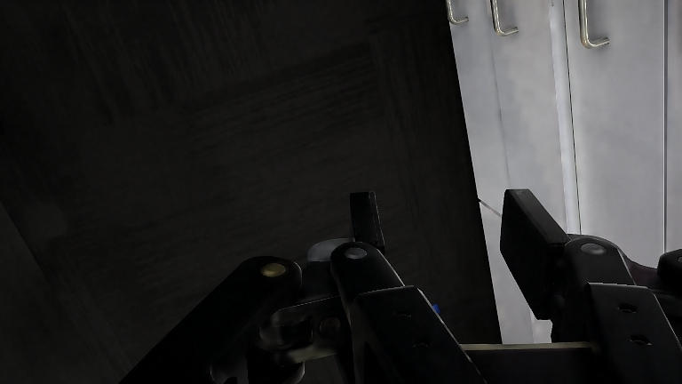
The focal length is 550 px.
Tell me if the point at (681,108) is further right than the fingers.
yes
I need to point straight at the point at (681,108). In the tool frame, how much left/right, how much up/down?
right: 28.3 centimetres and down: 4.6 centimetres
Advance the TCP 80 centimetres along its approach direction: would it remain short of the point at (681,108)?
no
